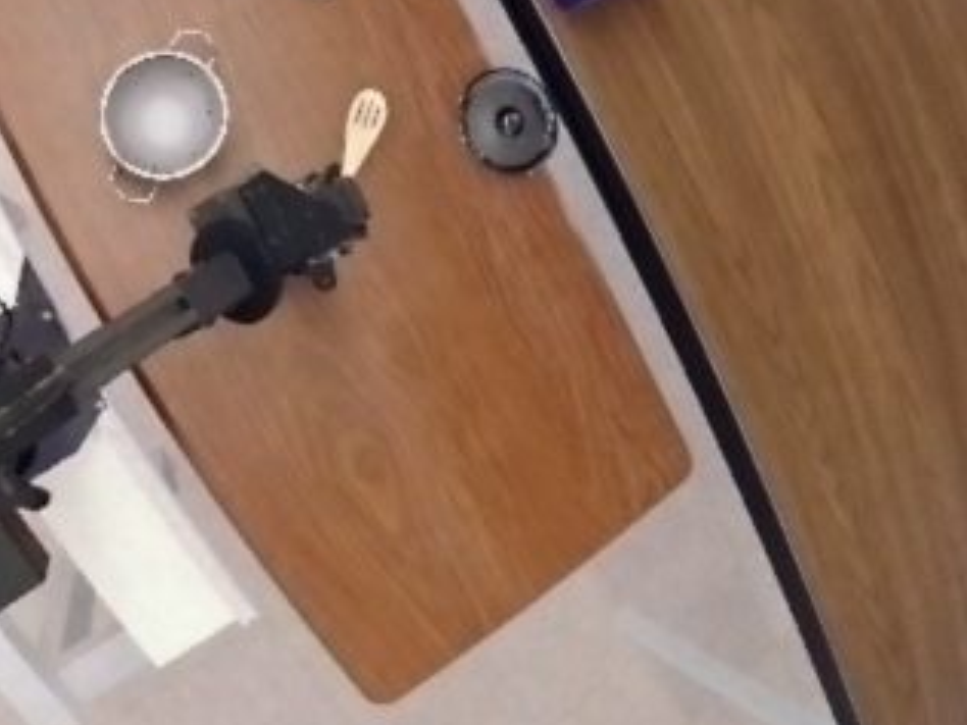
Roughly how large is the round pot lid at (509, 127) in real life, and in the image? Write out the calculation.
True size ≈ 9.9 cm
Opposite edges: (509, 67), (509, 176)
Size in the image = 176 − 67 = 109 px
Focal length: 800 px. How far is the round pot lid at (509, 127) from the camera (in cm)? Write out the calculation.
Distance from the camera = focal length × true size ÷ size in the image = 800 × 9.9 ÷ 109 = 72.7 cm
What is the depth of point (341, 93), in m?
0.641
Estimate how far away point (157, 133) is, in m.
0.571
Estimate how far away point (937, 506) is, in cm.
81.2
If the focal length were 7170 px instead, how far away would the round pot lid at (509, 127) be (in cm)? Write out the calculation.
Distance from the camera = focal length × true size ÷ size in the image = 7170 × 9.9 ÷ 109 = 651.2 cm
